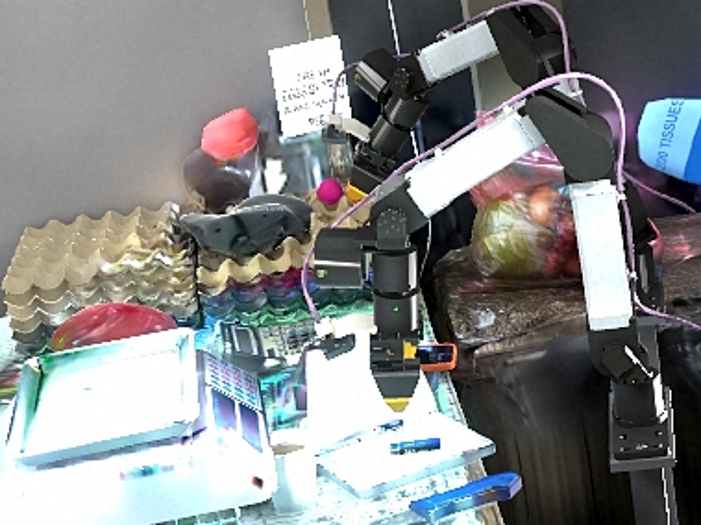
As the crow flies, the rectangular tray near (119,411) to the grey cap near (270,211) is 0.83m.
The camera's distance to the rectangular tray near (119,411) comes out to 2.40m.
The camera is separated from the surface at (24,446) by 2.34m.
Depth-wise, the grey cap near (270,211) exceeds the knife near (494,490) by 0.75m.
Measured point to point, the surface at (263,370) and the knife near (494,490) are 0.61m apart.
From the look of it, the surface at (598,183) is 2.38m from the camera.
